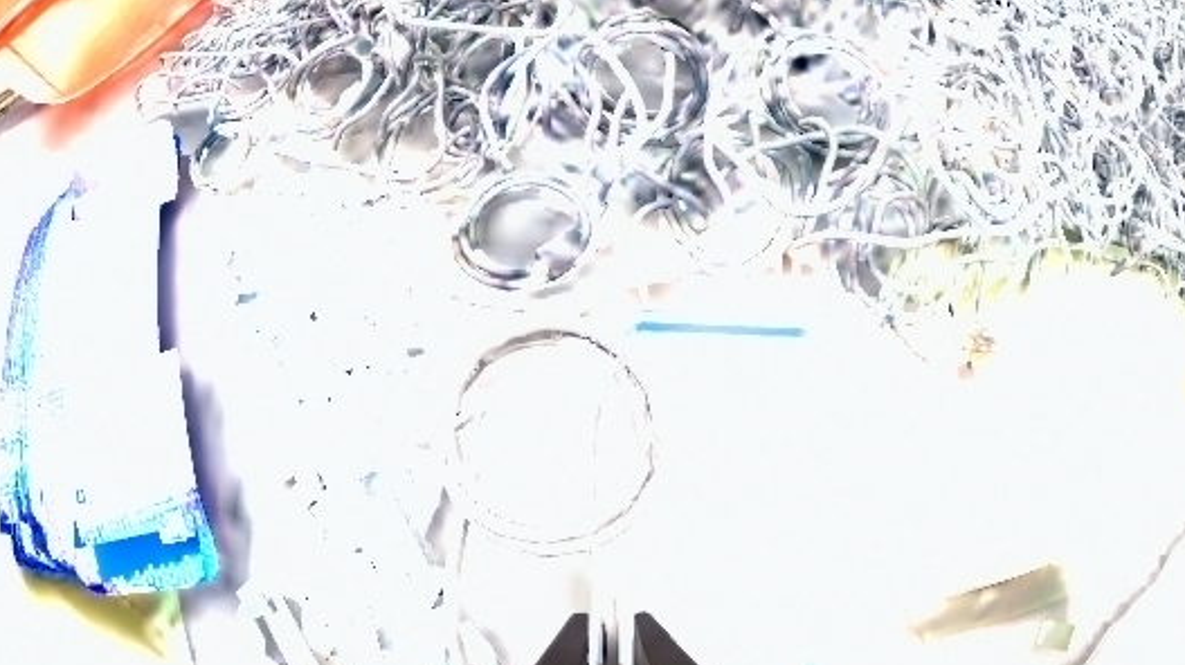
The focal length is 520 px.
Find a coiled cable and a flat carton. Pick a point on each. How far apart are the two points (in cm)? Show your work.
Coiled cable: at (585, 248), depth: about 18.0 cm
Flat carton: at (124, 472), depth: about 13.0 cm
Difference in the image plane: about 19.4 cm
Depth difference = 18.0 - 13.0 = 5.0 cm
Straight-line distance = sqrt(difference in the image plane^2 + depth difference^2) = sqrt(19.4^2 + 5.0^2) = 20.0 cm
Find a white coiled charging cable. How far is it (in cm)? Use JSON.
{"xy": [646, 452], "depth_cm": 10.2}
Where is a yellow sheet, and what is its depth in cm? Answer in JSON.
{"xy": [1044, 405], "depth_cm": 15.7}
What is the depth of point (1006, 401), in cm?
16.0
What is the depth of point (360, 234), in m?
0.185
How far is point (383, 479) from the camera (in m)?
0.148
